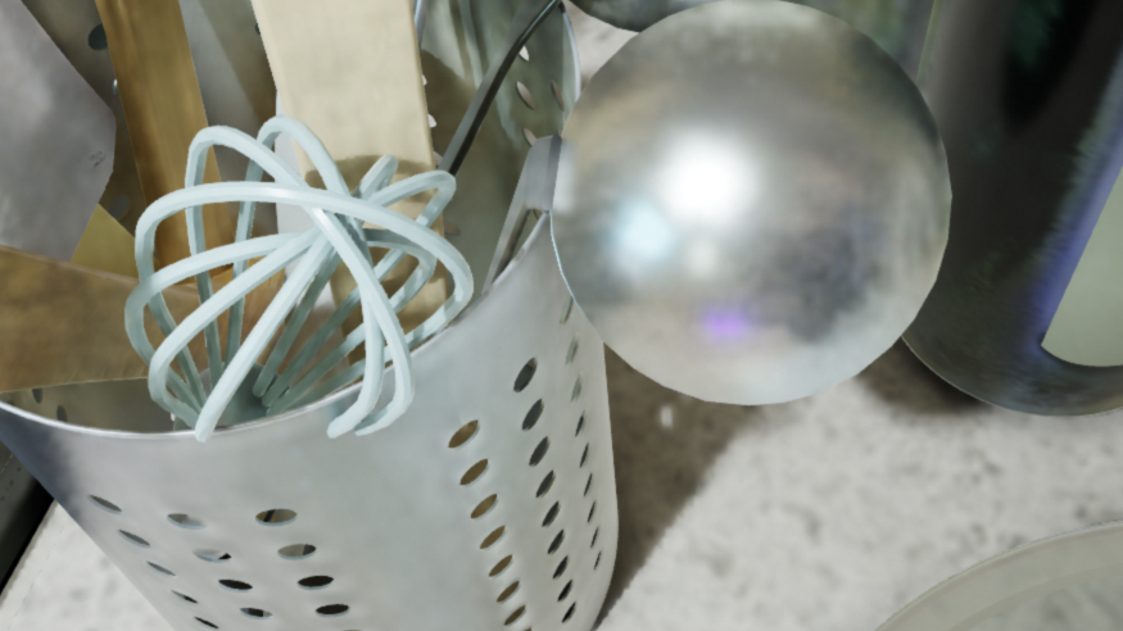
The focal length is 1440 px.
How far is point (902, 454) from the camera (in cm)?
38.3
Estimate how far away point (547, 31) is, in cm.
25.5
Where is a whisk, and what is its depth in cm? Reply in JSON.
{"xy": [258, 386], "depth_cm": 26.6}
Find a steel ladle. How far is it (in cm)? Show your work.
Pixel: (729, 132)
Edges: (652, 378), (831, 15)
Apparent size = √((831 − 652)² + (378 − 15)²) = 405 px
Actual size ≈ 5.8 cm
Distance from the camera = focal length × actual size / apparent size = 1440 × 5.8 / 405 = 20.6 cm
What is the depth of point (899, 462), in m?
0.382
